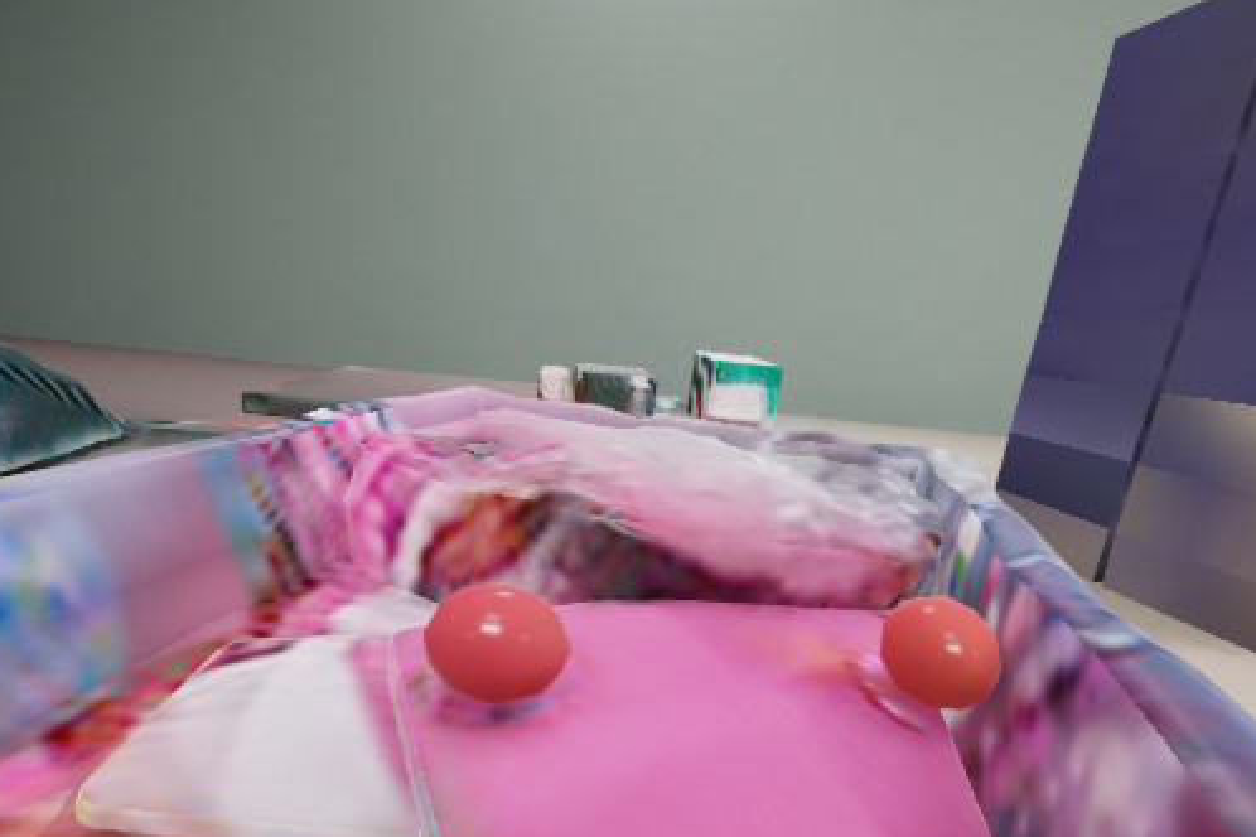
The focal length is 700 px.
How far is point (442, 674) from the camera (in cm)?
13.4
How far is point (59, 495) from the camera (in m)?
0.164
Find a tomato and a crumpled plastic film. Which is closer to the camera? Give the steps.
Tomato: pixel (523, 641), depth ≈ 13.2 cm
Crumpled plastic film: pixel (858, 543), depth ≈ 21.7 cm
Depths: 13.2 < 21.7
Closer: tomato
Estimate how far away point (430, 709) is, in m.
0.143
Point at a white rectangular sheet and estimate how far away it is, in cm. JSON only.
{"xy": [261, 762], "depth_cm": 14.3}
